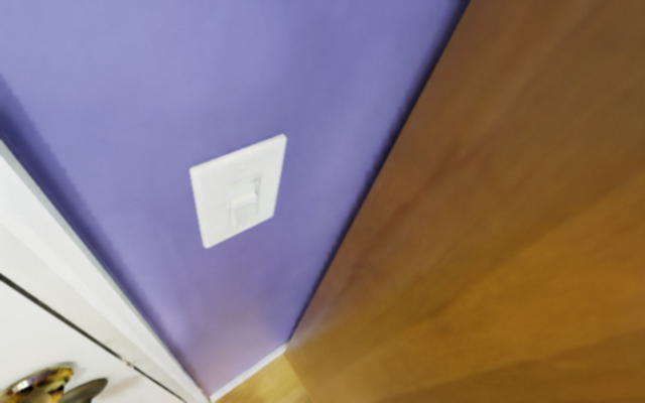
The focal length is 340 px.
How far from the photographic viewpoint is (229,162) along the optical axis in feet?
0.836

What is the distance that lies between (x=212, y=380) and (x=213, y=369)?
0.144m

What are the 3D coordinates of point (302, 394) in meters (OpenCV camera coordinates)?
(-0.073, 0.720, 1.287)

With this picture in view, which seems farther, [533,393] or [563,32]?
[533,393]

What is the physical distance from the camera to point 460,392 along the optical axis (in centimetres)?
48.6

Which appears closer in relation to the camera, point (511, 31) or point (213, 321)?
point (511, 31)

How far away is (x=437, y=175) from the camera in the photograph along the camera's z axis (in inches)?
14.13

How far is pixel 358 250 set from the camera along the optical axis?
1.819 feet

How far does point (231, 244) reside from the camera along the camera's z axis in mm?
382

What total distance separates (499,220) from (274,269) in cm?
34.2

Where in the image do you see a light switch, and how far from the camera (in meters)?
(225, 188), 0.277 meters

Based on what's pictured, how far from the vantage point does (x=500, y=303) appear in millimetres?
361

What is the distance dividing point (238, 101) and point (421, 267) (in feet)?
1.049

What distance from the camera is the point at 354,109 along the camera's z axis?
1.063 feet

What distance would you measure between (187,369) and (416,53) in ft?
2.305

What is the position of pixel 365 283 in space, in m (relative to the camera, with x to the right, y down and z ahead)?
(0.072, 0.138, 0.580)

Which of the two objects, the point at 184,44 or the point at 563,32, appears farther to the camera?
the point at 563,32

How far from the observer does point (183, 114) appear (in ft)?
0.679
